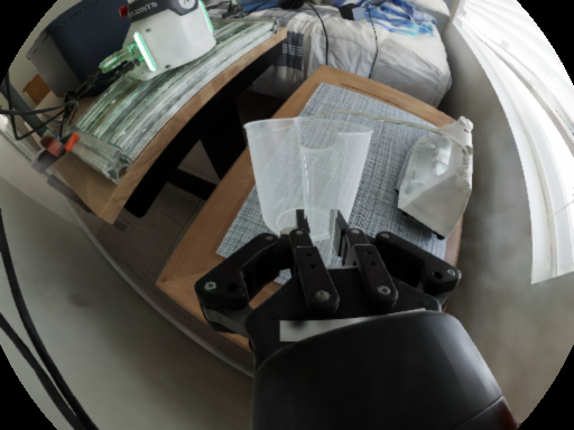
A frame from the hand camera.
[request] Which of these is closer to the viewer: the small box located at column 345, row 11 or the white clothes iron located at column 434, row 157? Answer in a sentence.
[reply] Comparing the small box located at column 345, row 11 with the white clothes iron located at column 434, row 157, the nearer to the camera is the white clothes iron.
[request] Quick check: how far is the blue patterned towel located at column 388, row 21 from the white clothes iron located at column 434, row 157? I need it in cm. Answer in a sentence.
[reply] A string stretched from the blue patterned towel located at column 388, row 21 to the white clothes iron located at column 434, row 157 would measure 91 cm.
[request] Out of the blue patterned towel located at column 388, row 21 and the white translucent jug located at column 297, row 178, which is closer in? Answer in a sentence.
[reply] Of the blue patterned towel located at column 388, row 21 and the white translucent jug located at column 297, row 178, the camera is closer to the white translucent jug.
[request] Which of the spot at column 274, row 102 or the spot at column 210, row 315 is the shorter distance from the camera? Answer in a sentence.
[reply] Of the spot at column 274, row 102 and the spot at column 210, row 315, the camera is closer to the spot at column 210, row 315.
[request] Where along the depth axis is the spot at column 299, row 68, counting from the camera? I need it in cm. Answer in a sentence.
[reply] The spot at column 299, row 68 has a depth from the camera of 74 cm.
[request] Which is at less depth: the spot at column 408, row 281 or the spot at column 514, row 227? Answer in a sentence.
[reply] Measured from the camera, the closer of the spot at column 408, row 281 and the spot at column 514, row 227 is the spot at column 408, row 281.
